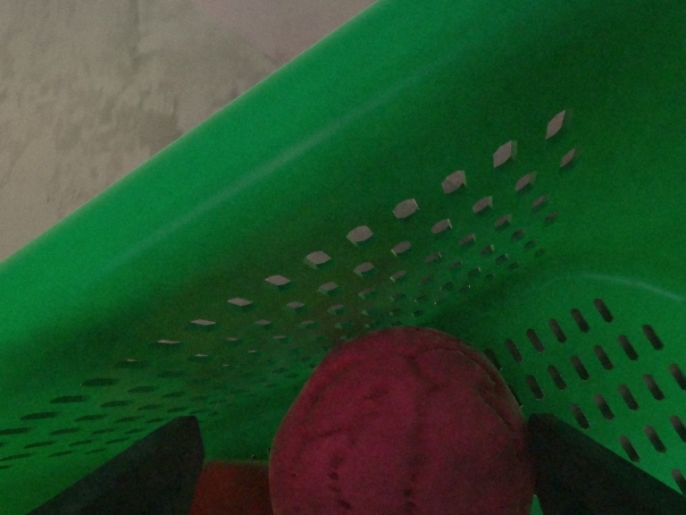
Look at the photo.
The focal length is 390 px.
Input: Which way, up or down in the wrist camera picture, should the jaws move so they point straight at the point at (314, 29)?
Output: Up.
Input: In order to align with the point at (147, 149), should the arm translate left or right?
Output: Left.
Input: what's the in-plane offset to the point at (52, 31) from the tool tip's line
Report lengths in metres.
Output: 0.167 meters left; 0.114 meters up.
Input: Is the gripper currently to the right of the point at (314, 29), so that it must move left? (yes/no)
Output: Yes.
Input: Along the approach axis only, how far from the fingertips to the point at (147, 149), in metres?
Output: 0.113 meters.
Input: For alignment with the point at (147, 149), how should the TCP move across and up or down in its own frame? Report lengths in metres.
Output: 0.098 meters left; 0.057 meters up.
